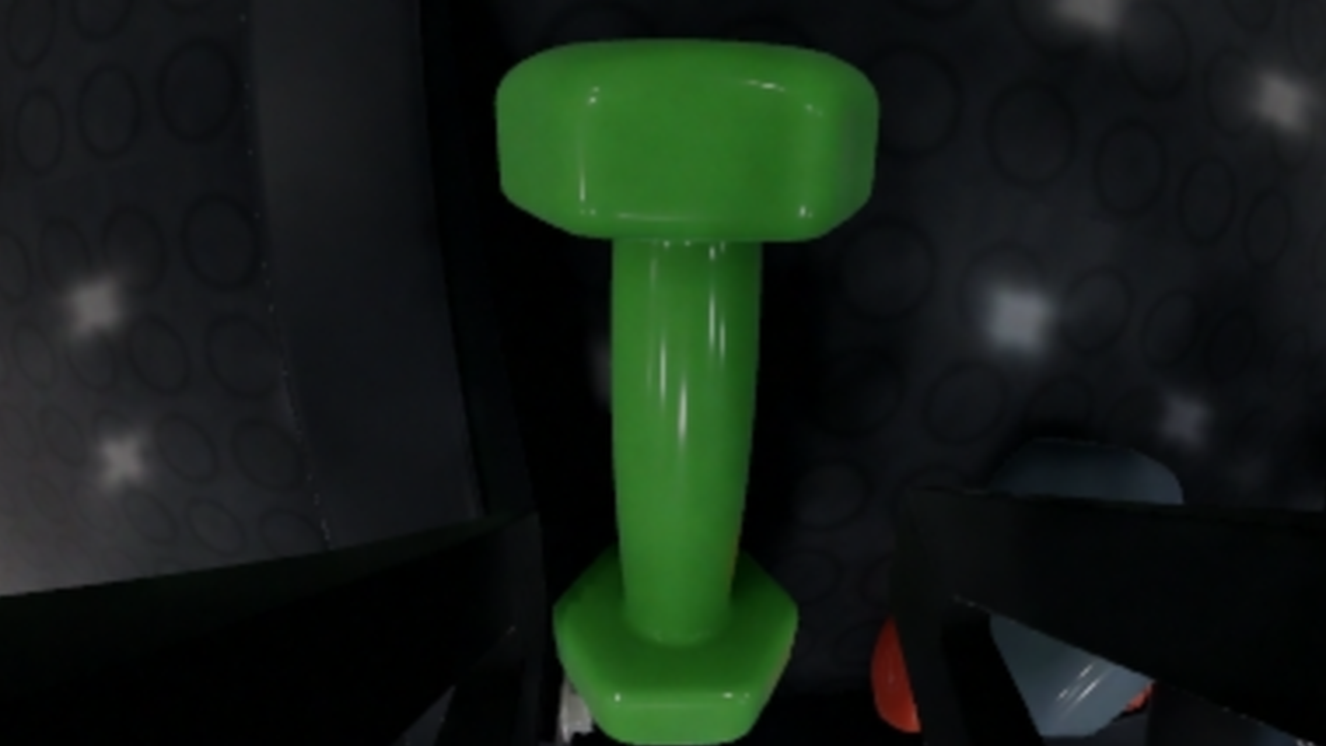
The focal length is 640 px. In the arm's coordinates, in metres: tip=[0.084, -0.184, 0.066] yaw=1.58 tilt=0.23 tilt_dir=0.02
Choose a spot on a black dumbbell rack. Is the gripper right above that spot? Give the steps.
Black dumbbell rack: at (344, 120)
Spot straight below the gripper: (696, 363)
Error right in the image ≈ -0.066 m
Error up in the image ≈ 0.045 m
Image right, in the arm's axes = (cos(yaw), sin(yaw)) = (cos(1.58), sin(1.58)) = (-0.009, 1.000)
Image up, in the arm's axes = (-sin(yaw), cos(yaw)) = (-1.000, -0.009)
Move = error right · image right + error up · image up = -0.066 · (-0.009, 1.000) + 0.045 · (-1.000, -0.009) = (-0.044, -0.066) m
Goal = tip + move = (0.084, -0.184) + (-0.044, -0.066) = (0.040, -0.250) m
Distance to move = √((-0.044)² + (-0.066)²) = 0.079 m
Lined up (within 0.02 m)? 0.079 ≥ 0.02, so no
